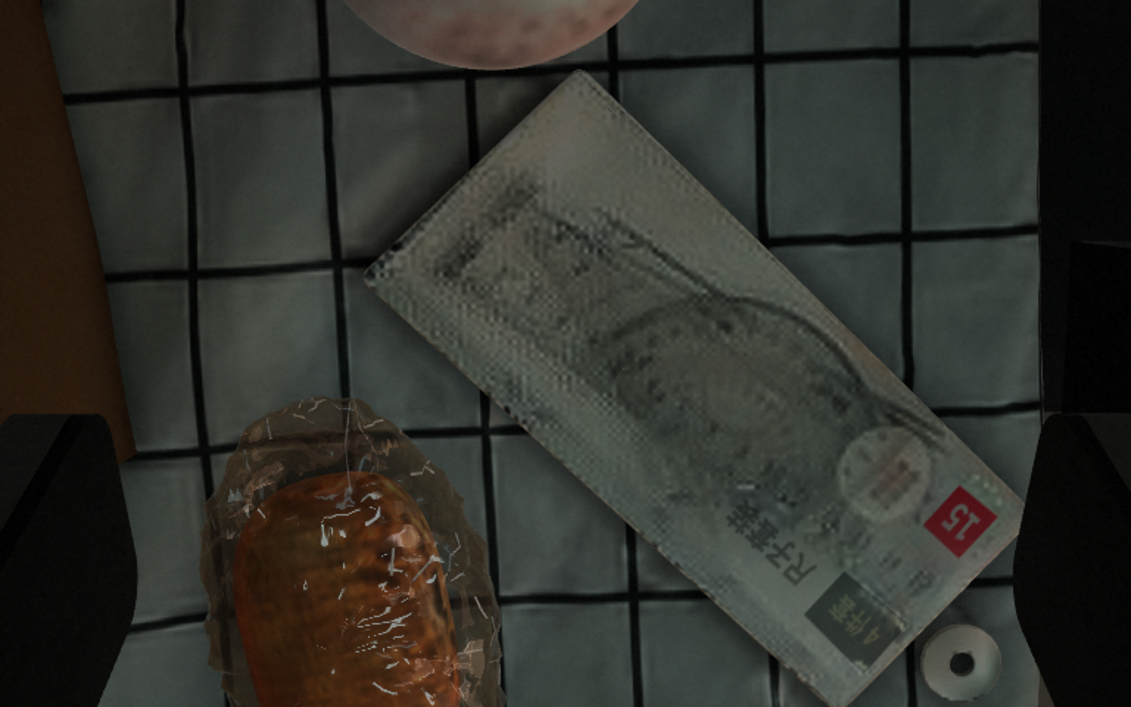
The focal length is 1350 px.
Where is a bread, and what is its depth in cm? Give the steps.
Pixel: (323, 563)
Endpoints: (200, 550), (487, 550)
Apparent size = 487 − 200 = 287 px
Real size ≈ 7.3 cm
Depth = focal length × real size / apparent size = 1350 × 7.3 / 287 = 34.3 cm
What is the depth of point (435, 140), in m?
0.362
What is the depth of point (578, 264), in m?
0.356
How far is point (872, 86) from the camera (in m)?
0.358
